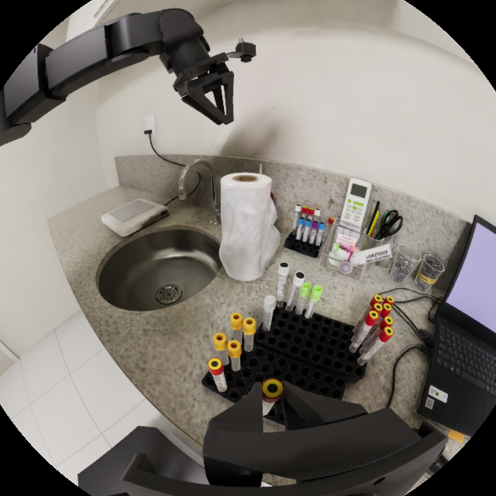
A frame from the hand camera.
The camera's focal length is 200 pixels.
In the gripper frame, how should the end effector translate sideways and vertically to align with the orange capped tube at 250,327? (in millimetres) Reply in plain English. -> It's 13 mm to the left and 13 mm up in the gripper's frame.
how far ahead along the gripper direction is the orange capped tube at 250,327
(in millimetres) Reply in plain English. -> The orange capped tube at 250,327 is 108 mm ahead.
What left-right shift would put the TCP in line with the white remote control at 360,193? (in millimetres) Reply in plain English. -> I'd say 241 mm to the right.
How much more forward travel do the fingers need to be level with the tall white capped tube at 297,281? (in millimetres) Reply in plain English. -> 157 mm from the fingertips.
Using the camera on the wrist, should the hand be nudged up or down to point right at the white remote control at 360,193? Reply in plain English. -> Up.
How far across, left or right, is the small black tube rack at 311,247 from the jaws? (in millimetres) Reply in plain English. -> Approximately 144 mm to the right.
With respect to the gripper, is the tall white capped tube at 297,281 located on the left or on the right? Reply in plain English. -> right
